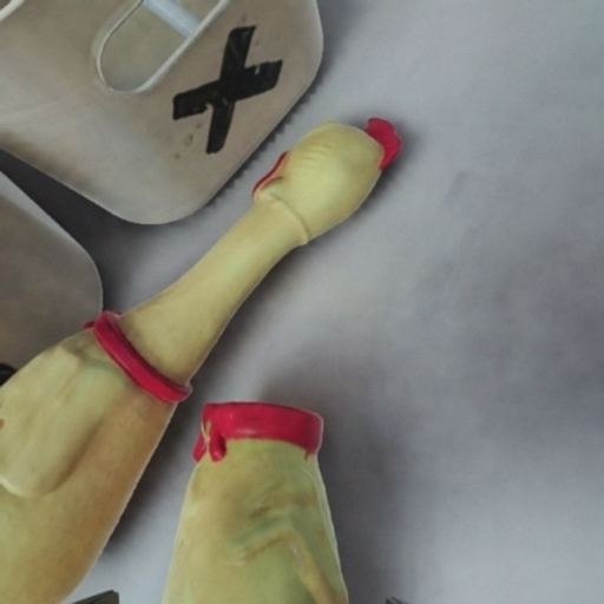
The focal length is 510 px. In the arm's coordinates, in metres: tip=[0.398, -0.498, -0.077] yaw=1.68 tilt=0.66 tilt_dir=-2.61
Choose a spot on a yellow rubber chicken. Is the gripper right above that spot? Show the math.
Yellow rubber chicken: pixel (57, 504)
Spot straight below the gripper: (266, 595)
Gap right in the picture ≈ -0.080 m
Gap up in the picture ≈ 0.021 m
Picture right, in the arm's axes = (cos(yaw), sin(yaw)) = (cos(1.68), sin(1.68)) = (-0.109, 0.994)
Picture up, in the arm's axes = (-sin(yaw), cos(yaw)) = (-0.994, -0.109)
Move = gap right × picture right + gap up × picture up = -0.080 × (-0.109, 0.994) + 0.021 × (-0.994, -0.109) = (-0.012, -0.082) m
Target = tip + move = (0.398, -0.498) + (-0.012, -0.082) = (0.386, -0.580) m
Length of the move = √((-0.012)² + (-0.082)²) = 0.083 m
Lined up (within 0.02 m)? 0.083 ≥ 0.02, so no
